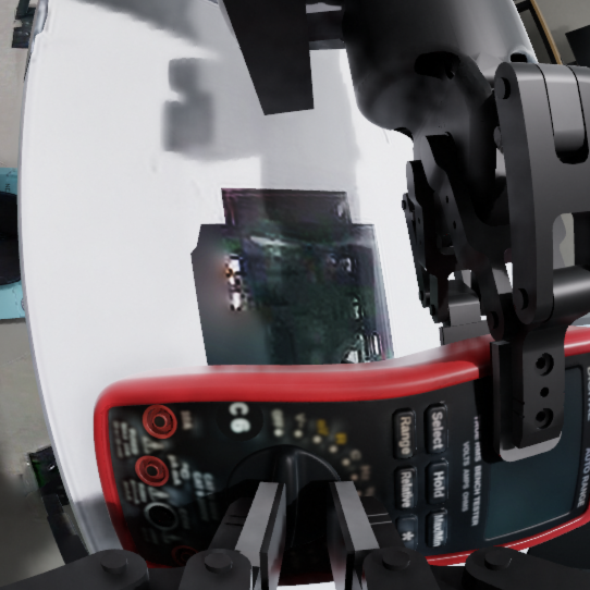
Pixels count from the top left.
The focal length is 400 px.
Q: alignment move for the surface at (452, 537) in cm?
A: right by 4.8 / down by 1.9
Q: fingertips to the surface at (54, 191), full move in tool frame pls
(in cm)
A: left by 9.6 / up by 10.1 / forward by 3.1
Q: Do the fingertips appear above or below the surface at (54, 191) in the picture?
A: below
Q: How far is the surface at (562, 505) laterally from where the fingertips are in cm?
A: right by 9.1
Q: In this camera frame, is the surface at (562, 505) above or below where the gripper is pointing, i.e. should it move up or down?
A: down
